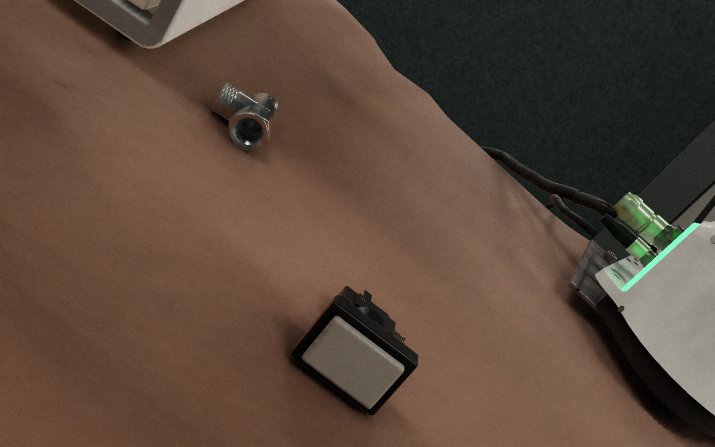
**Depth comparison between the black push switch at (342,331) and the metal tee fitting at (257,127): which is farther?
A: the black push switch
B: the metal tee fitting**
B

**Which one is deeper in the image, pixel (338,257) or pixel (686,241)?
A: pixel (338,257)
B: pixel (686,241)**
B

**I need the actual distance from pixel (113,55) to the black push switch at (342,331), not the on-screen one.
A: 2.5 centimetres
B: 11.4 centimetres
C: 24.2 centimetres
D: 5.4 centimetres**
C

**Can you tell how far pixel (452,315) is from the camera?
A: 22.8 centimetres
B: 45.0 centimetres**
B

**Do you think pixel (209,369) or pixel (627,309) is closer to the camera?
A: pixel (209,369)
B: pixel (627,309)**
A

**I'd like the distance from the camera to pixel (113,55).
A: 89.8 centimetres
B: 43.4 centimetres**
B

